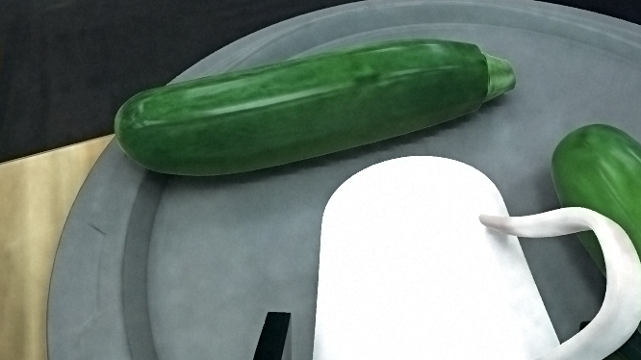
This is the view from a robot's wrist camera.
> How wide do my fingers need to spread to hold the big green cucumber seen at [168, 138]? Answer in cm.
4.3 centimeters
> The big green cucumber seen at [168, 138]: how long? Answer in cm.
18.4 centimeters
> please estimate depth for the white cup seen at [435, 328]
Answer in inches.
4.6 inches
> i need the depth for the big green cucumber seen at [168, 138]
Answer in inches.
8.2 inches
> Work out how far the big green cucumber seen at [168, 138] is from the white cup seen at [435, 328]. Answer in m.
0.139 meters
